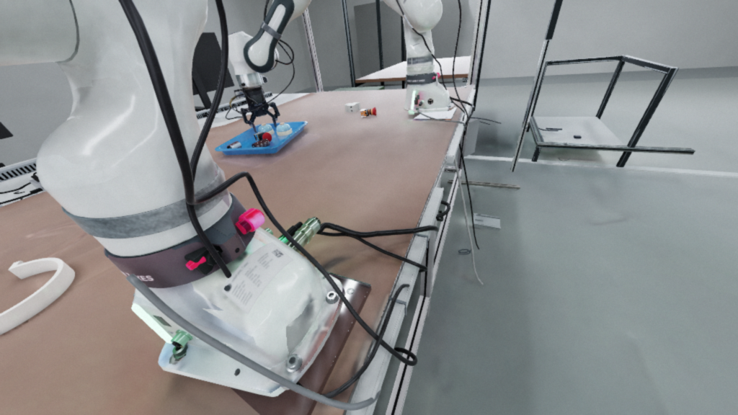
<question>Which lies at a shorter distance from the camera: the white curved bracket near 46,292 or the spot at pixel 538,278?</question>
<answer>the white curved bracket near 46,292</answer>
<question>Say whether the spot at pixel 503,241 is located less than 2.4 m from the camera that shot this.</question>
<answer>yes</answer>
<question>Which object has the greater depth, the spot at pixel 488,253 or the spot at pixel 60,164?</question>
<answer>the spot at pixel 488,253</answer>
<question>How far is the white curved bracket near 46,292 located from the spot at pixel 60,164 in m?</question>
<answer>0.425 m</answer>
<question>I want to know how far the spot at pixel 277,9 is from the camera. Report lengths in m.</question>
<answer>0.779 m</answer>
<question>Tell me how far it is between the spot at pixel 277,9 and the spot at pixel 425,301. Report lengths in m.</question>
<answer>1.175 m</answer>
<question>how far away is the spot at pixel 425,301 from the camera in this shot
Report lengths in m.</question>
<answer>0.963 m</answer>
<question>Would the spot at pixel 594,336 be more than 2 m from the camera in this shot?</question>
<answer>no</answer>
